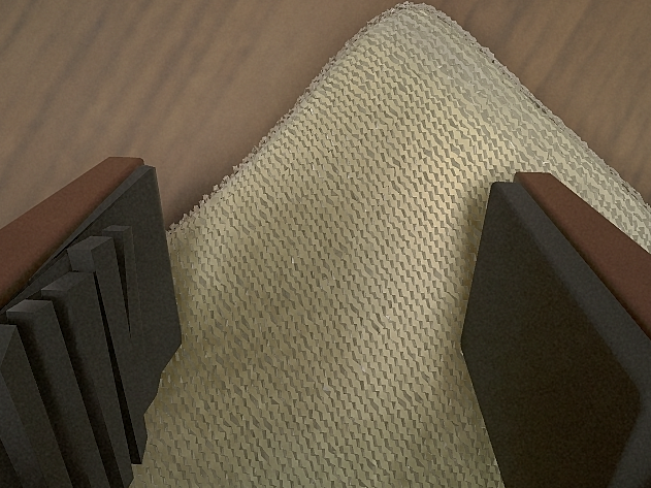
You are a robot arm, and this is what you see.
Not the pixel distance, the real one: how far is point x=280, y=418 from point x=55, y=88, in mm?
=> 79 millimetres
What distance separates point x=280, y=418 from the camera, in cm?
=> 7 centimetres
